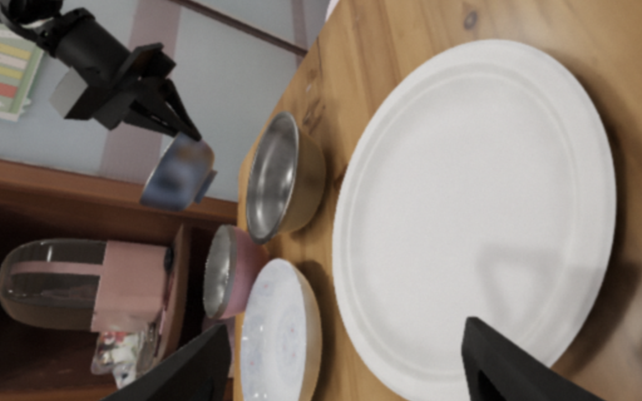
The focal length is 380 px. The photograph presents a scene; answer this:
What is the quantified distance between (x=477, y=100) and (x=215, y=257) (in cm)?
44.0

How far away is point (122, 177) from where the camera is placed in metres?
0.930

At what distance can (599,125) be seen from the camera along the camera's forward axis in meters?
0.157

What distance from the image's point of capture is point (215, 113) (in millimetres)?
1168

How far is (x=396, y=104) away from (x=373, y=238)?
0.113 m

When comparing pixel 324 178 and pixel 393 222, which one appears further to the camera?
pixel 324 178

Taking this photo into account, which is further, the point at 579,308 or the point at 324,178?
the point at 324,178

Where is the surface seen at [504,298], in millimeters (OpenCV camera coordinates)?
(104, 55, 201)

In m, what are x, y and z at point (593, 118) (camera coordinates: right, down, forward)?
(0.121, -0.036, 0.160)

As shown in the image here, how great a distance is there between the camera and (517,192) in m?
0.207

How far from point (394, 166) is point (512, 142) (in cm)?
11.1

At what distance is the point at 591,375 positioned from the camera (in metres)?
0.157

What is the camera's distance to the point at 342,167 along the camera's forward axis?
1.295 feet

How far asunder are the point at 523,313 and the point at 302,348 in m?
0.249

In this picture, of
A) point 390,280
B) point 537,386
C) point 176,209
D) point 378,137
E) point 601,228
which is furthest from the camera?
point 176,209

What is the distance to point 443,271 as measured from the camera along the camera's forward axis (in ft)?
0.804

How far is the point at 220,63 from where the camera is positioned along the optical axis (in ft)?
4.221
